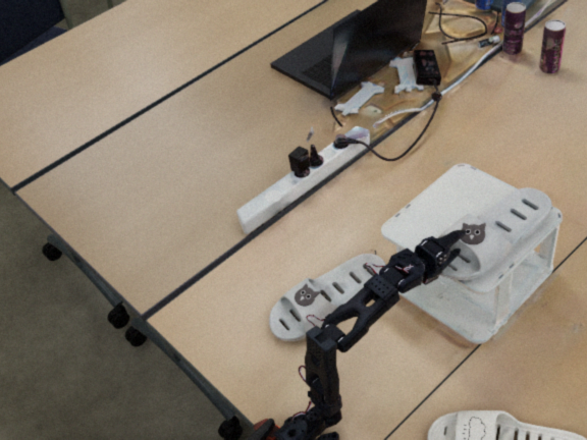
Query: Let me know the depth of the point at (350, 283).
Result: 1.50 m
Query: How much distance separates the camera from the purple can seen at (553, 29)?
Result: 1.82 m
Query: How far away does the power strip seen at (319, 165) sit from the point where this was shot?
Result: 1.71 m
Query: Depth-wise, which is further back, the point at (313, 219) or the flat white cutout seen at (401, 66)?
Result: the flat white cutout seen at (401, 66)
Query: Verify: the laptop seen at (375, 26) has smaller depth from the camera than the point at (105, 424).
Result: yes
